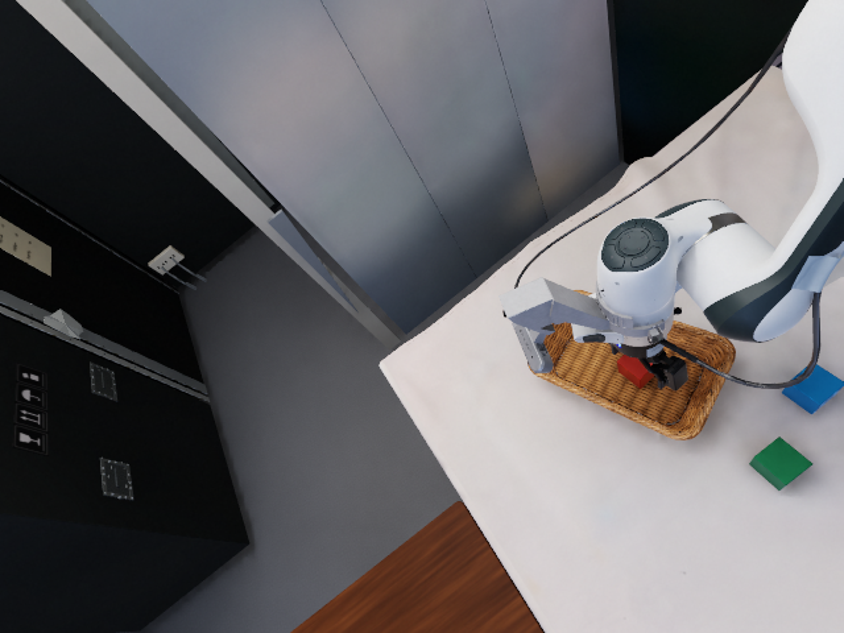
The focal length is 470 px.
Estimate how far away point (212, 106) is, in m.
1.111
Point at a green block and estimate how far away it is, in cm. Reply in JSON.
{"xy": [785, 462], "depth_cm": 67.5}
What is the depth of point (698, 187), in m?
0.992
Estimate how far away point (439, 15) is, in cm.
123.8
